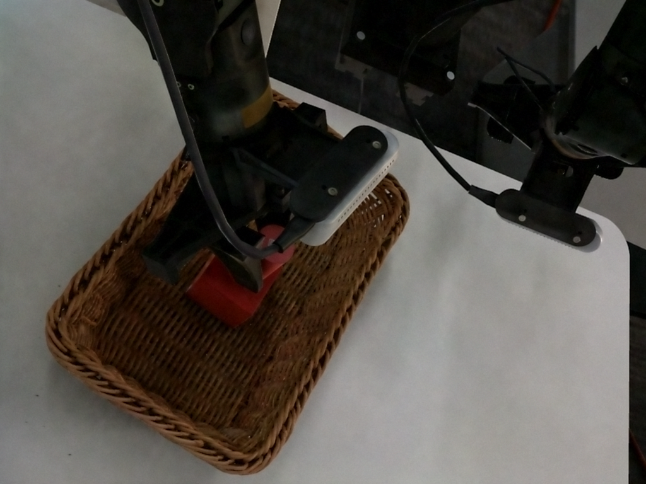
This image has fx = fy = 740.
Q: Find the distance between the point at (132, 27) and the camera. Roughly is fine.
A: It's 0.67 m away.
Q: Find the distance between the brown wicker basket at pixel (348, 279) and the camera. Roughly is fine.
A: It's 0.63 m away.
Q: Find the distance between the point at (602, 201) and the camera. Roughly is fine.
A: It's 1.27 m away.
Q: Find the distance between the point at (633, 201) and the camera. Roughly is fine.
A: It's 1.31 m away.
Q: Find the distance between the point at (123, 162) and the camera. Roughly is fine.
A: It's 0.63 m away.
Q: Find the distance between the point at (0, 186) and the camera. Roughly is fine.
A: It's 0.58 m away.
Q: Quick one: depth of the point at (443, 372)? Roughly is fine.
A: Around 0.70 m.
